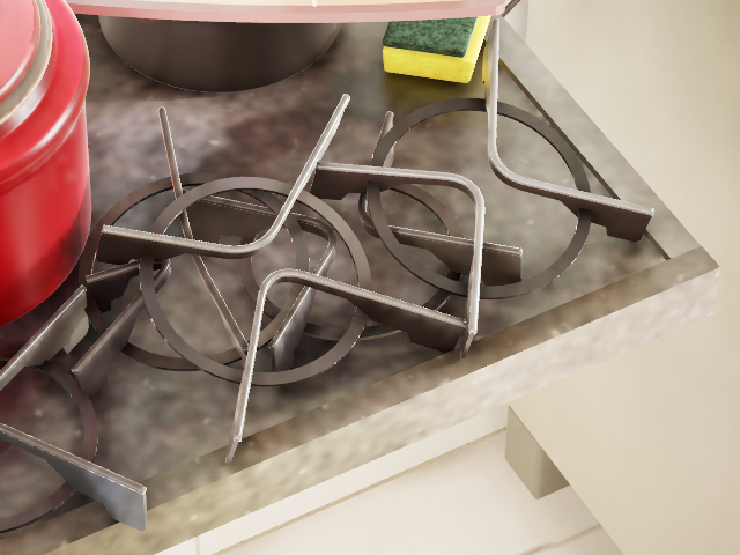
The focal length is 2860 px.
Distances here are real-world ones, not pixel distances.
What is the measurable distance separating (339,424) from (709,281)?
26.4 cm

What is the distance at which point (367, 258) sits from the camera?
180.3 centimetres

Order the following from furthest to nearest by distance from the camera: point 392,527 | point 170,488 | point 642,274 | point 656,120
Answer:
point 392,527 → point 656,120 → point 642,274 → point 170,488

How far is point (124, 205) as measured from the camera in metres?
1.78

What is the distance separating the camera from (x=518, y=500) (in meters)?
2.83

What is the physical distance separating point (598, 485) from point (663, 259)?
877mm

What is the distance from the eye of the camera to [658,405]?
2473 millimetres

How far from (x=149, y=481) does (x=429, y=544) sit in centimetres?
114.0

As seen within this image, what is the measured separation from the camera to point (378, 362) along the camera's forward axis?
1745 mm

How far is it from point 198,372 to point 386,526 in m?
1.09

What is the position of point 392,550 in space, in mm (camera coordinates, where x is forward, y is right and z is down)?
(2782, 22, 266)

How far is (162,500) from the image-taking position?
5.456 feet

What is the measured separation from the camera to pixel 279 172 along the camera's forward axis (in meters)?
1.85

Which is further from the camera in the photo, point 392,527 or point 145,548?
point 392,527

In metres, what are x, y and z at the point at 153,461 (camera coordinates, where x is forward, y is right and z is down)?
(1.691, -0.128, 0.109)

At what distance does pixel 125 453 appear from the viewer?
66.73 inches

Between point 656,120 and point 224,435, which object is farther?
point 656,120
